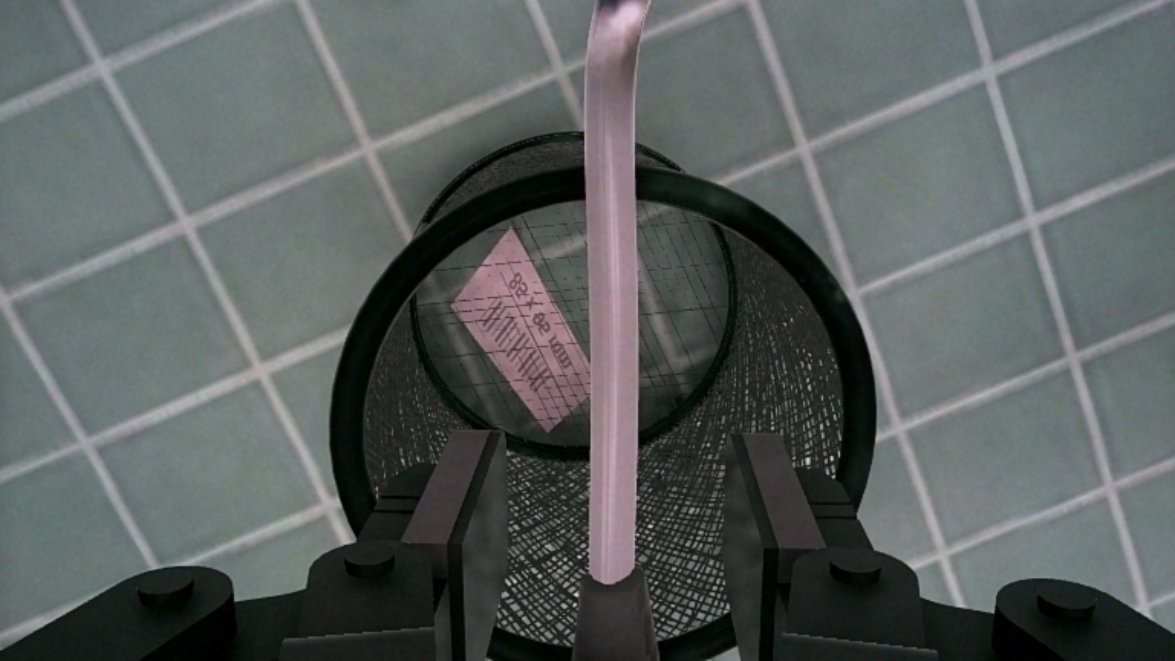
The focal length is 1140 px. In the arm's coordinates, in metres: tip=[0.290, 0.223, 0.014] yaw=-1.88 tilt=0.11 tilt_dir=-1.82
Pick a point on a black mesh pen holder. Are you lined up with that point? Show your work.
Black mesh pen holder: pixel (527, 363)
Spot straight below the gripper: (597, 438)
Gap right in the image ≈ -0.010 m
Gap up in the image ≈ -0.019 m (as if seen from straight overhead; perspective puts the point's pixel above the landing spot)
Image right, in the arm's axes = (cos(yaw), sin(yaw)) = (cos(-1.88), sin(-1.88)) = (-0.304, -0.953)
Image up, in the arm's axes = (-sin(yaw), cos(yaw)) = (0.953, -0.304)
Move = gap right × image right + gap up × image up = -0.010 × (-0.304, -0.953) + (-0.019) × (0.953, -0.304) = (-0.015, 0.015) m
Goal = tip + move = (0.290, 0.223) + (-0.015, 0.015) = (0.275, 0.238) m
Distance to move = √((-0.015)² + 0.015²) = 0.021 m
Lined up (within 0.02 m)? 0.021 ≥ 0.02, so no
